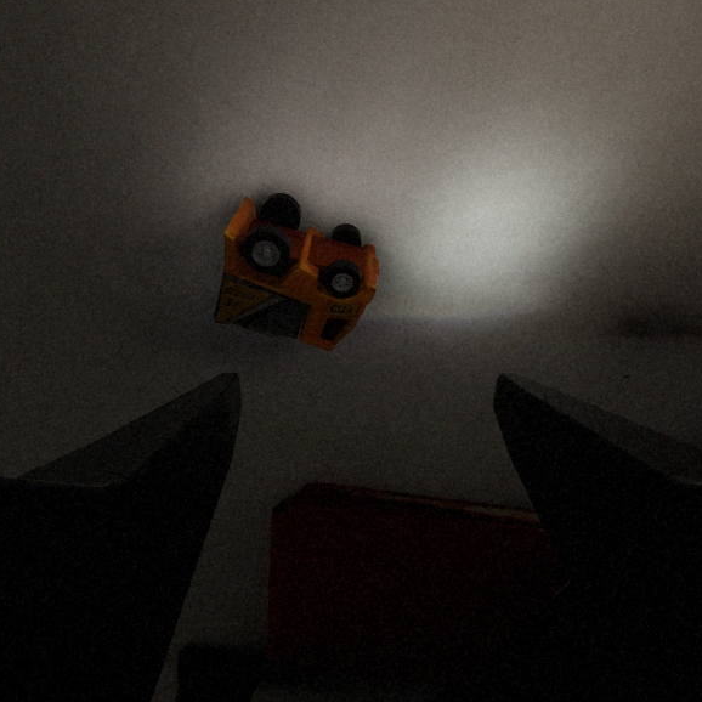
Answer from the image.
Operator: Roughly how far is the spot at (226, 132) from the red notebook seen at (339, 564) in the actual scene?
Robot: 8.4 in
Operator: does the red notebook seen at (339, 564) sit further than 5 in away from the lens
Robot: Yes
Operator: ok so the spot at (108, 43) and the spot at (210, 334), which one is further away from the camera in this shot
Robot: The spot at (210, 334)
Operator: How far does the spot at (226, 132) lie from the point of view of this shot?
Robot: 4.8 in
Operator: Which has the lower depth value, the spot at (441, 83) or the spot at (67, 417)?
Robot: The spot at (441, 83)
